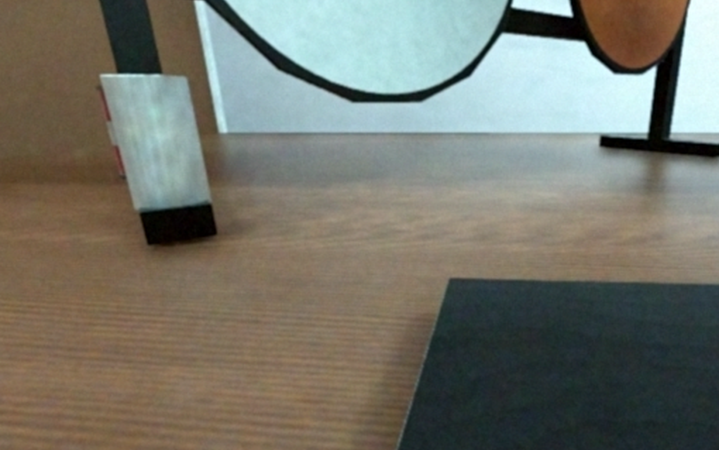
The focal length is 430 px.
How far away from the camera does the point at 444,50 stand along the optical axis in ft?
0.720

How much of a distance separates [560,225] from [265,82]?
634 mm

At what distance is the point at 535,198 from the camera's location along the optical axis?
0.196 m

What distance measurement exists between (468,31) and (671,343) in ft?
0.683

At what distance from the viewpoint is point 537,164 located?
30.3 cm

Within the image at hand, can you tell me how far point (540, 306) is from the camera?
0.065 metres

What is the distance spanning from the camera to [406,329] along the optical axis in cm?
8.9

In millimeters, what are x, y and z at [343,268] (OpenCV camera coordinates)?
(-1, 13, 127)

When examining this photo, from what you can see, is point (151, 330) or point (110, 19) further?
point (110, 19)

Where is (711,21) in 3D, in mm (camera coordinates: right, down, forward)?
(461, -264, 480)

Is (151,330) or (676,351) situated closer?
(676,351)

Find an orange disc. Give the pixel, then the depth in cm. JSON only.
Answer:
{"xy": [633, 19], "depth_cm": 26.5}

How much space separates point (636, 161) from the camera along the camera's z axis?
294mm

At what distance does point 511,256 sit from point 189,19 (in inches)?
27.56

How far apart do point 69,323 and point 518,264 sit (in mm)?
106

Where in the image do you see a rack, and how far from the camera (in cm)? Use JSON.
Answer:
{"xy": [136, 96], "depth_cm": 15.5}

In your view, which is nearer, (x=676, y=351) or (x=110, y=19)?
(x=676, y=351)

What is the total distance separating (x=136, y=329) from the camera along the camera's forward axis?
0.343 feet

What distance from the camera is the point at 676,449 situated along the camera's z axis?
0.111 feet
